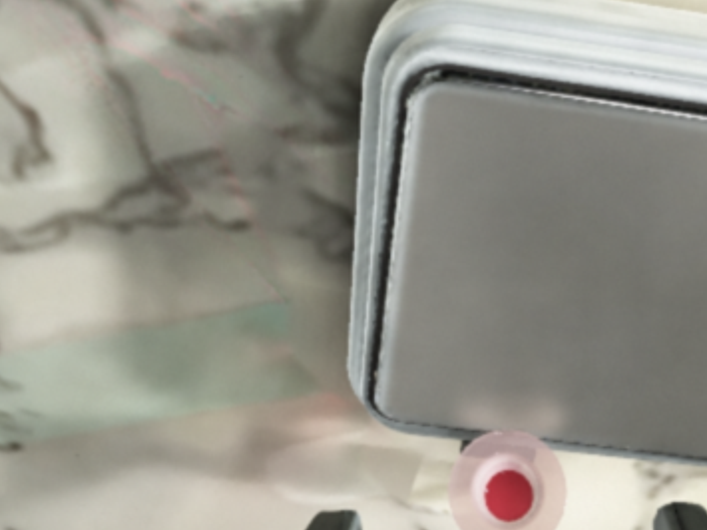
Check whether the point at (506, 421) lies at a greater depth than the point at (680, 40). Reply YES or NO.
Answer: YES
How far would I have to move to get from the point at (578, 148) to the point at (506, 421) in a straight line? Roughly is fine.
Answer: 4 centimetres
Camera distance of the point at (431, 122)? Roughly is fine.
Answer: 9 centimetres
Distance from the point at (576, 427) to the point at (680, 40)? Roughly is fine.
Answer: 5 centimetres
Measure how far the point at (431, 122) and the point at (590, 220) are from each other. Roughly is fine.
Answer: 2 centimetres
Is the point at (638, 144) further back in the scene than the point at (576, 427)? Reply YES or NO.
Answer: NO
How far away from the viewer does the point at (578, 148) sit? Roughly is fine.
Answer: 8 centimetres
